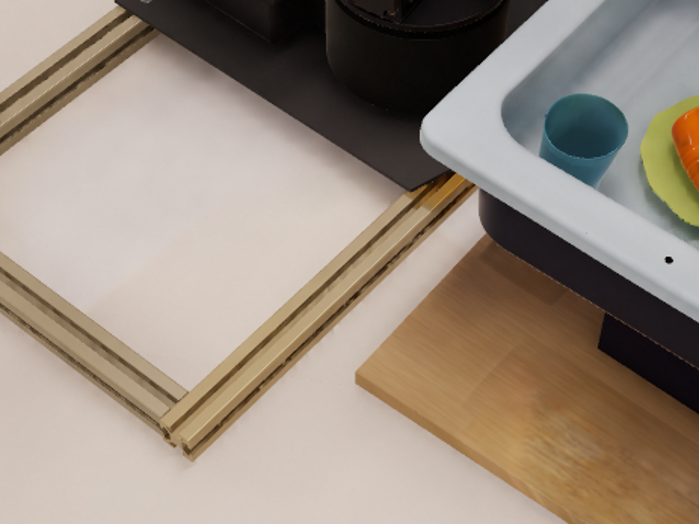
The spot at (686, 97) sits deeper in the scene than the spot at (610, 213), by 11.2 cm.
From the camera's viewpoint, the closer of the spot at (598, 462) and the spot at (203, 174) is the spot at (598, 462).
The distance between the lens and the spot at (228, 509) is 73.8 cm.
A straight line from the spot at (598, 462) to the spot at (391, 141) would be 21.7 cm long.
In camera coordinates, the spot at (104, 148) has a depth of 87.6 cm.
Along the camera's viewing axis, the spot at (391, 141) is 84.6 cm out.
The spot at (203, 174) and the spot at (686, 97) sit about 26.7 cm from each other.
